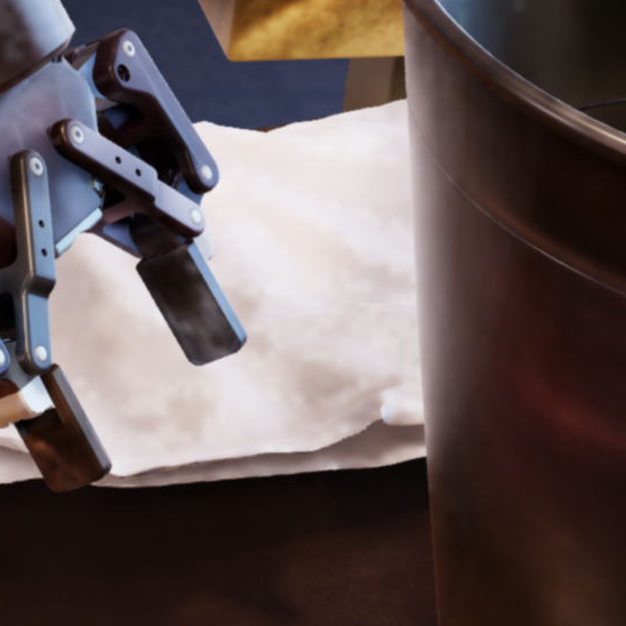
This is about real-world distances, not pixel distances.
The direct distance between point <179, 23> and point <482, 496> works out to 5.3 feet.
Point <179, 23> sits 9.8 feet from the camera.
Point <625, 269> is at a depth of 4.2 feet.
Of point <85, 217> and point <130, 265>, the one with the larger depth is point <130, 265>.
The image puts point <479, 382> at a depth of 4.5 feet.
Seen from the camera, point <96, 496> lies at a depth of 5.1 feet.
Relative to the camera, point <482, 496> sits at a depth of 4.6 feet.
The 3D distance between point <479, 382> and point <85, 217> comes to 0.4 feet.
